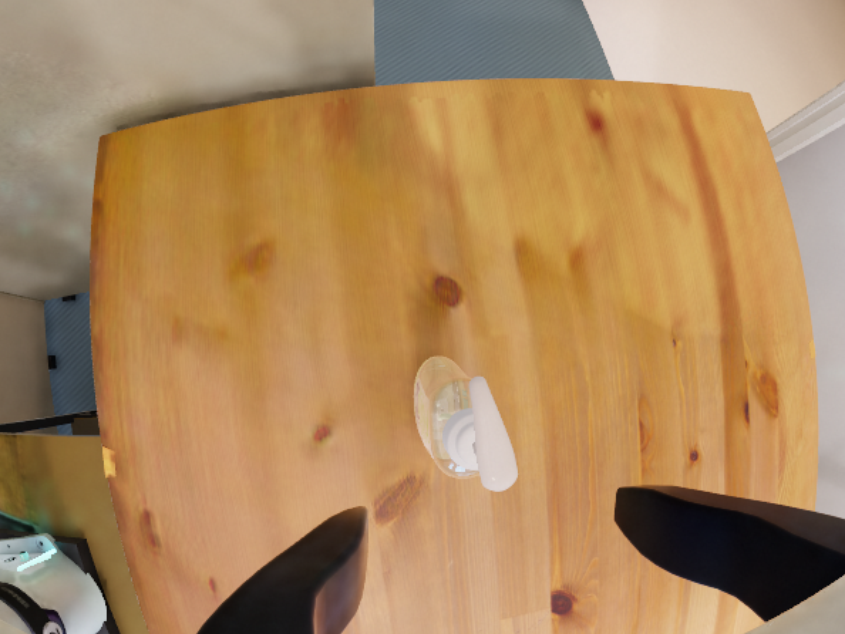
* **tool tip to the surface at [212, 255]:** 0.307 meters.
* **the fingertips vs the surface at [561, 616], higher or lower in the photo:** Higher.
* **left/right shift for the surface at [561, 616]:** Right by 0.119 meters.
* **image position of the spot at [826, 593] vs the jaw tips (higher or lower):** Lower.
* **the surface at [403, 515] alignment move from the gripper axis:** Left by 0.023 meters, down by 0.078 meters.
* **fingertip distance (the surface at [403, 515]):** 0.227 meters.
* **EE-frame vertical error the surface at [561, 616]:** Down by 0.198 meters.
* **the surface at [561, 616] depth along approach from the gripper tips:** 0.212 meters.
